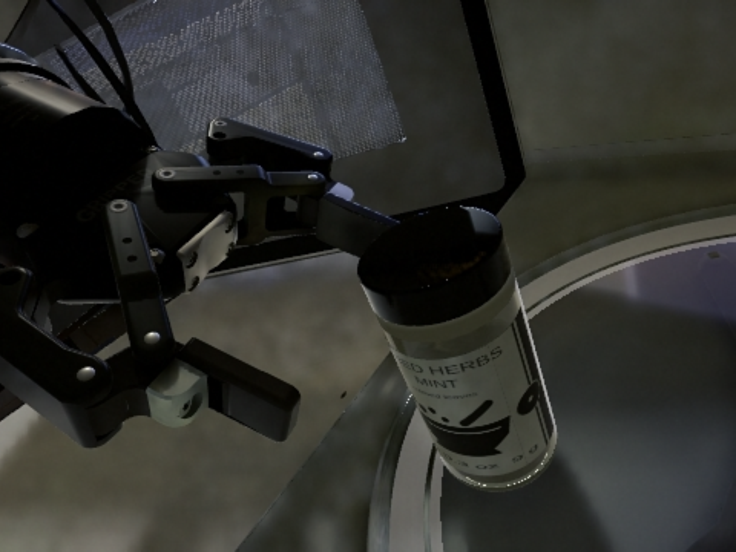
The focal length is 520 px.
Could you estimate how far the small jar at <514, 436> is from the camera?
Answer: 6.5 inches.
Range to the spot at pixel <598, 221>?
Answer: 11.2 inches.
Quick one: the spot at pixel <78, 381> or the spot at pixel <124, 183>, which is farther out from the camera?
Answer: The spot at pixel <124, 183>.
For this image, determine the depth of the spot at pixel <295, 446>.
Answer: 12.0 inches.
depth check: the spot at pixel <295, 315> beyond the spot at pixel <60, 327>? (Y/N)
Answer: Y.
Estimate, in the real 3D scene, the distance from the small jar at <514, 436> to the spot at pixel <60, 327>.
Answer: 8.8 inches.
